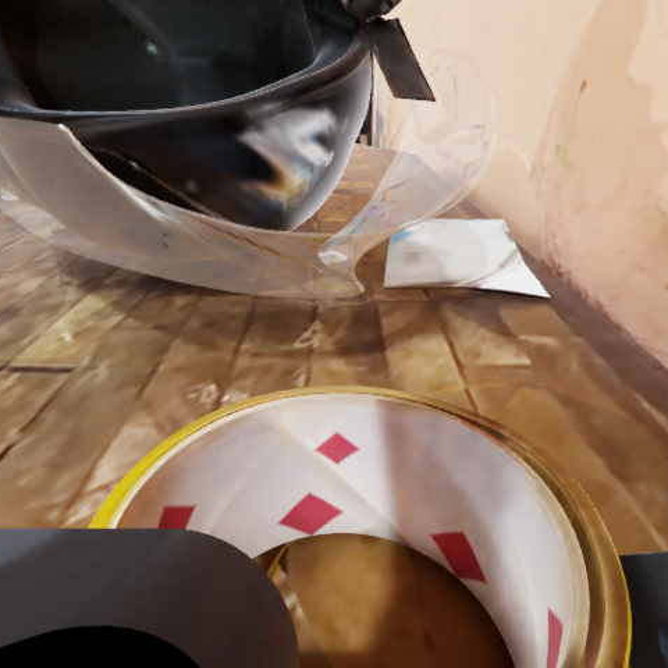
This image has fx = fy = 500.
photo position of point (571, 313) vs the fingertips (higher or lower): higher
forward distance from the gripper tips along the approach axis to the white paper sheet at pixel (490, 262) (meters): 0.25
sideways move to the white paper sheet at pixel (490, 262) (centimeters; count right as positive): 10
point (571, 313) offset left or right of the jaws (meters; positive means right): 0.13
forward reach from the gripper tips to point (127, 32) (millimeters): 265
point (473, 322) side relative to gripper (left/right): right
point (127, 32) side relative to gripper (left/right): left
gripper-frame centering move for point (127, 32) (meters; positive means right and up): -0.17, 0.30
